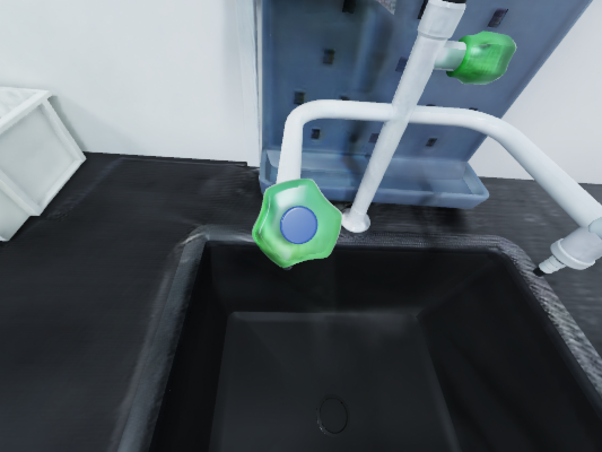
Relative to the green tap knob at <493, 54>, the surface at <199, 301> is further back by 17 centimetres.
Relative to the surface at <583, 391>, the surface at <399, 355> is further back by 28 centimetres.
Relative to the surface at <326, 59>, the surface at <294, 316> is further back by 28 centimetres.
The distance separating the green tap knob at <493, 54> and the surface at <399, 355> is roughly 61 centimetres.
